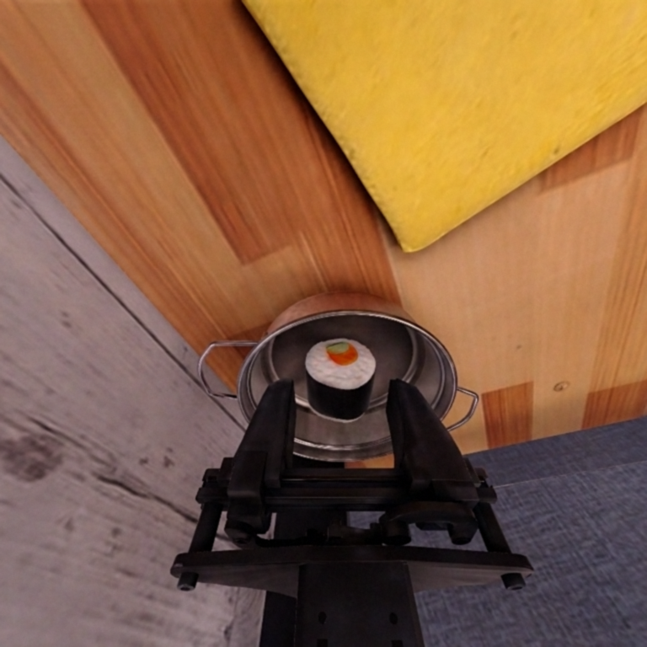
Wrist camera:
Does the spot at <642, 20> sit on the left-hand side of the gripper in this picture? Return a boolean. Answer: false
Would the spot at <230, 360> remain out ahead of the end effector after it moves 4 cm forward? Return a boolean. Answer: false
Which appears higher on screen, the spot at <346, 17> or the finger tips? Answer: the spot at <346, 17>
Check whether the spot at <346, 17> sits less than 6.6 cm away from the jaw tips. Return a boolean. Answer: false
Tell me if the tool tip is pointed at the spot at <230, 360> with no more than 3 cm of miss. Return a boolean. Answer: false
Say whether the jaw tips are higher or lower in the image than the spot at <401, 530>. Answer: higher
